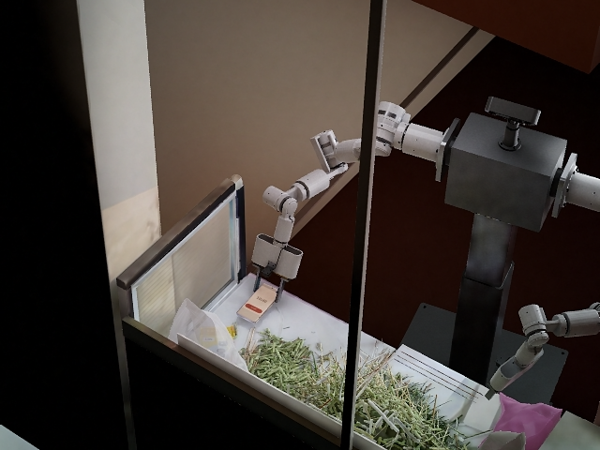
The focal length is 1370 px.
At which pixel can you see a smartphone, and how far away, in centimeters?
[267, 293], 449.0 centimeters

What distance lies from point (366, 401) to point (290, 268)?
692mm

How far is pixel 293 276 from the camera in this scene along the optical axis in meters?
4.411

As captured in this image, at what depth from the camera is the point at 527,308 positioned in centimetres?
384.4

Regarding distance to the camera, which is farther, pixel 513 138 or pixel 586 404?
pixel 586 404

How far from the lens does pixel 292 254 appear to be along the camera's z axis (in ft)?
14.351

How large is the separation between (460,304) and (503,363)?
23.70 inches

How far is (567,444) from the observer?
3.960 metres

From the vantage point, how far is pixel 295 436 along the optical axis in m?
3.836

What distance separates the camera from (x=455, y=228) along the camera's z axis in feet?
19.042

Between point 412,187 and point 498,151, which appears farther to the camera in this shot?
point 412,187

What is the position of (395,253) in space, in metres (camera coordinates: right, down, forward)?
(0.394, 0.118, 5.693)

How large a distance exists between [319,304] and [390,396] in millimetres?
1560

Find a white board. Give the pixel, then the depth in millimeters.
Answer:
(268, 390), 3828 millimeters

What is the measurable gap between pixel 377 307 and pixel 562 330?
169.5 cm

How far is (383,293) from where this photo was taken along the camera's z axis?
217.84 inches

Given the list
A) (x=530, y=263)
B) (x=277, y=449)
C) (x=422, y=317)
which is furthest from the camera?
(x=530, y=263)

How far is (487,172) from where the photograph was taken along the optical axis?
4055mm

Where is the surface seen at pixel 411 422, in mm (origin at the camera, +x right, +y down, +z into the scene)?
(316, 561, 3908)
